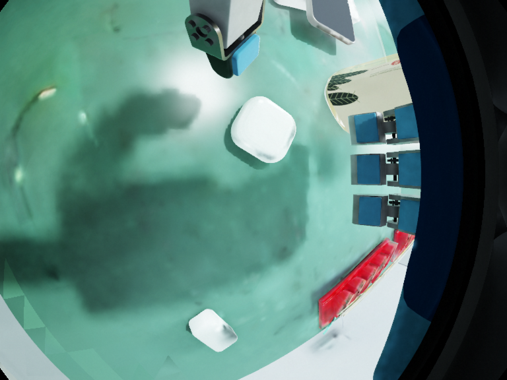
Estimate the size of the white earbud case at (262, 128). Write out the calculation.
Actual size: about 5.1 cm
Endpoints: (238, 113), (290, 145)
Size in pixels = sqrt((290 - 238)^2 + (145 - 113)^2) = 61 px
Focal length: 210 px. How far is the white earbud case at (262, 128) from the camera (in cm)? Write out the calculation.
Distance = focal length * actual size / size in pixels = 210 * 5.1 / 61 = 17.6 cm
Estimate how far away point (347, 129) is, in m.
0.231
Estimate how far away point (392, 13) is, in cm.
0.9
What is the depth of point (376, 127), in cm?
13.8
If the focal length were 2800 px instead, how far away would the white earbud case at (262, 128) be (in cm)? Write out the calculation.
Distance = focal length * actual size / size in pixels = 2800 * 5.1 / 61 = 234.1 cm
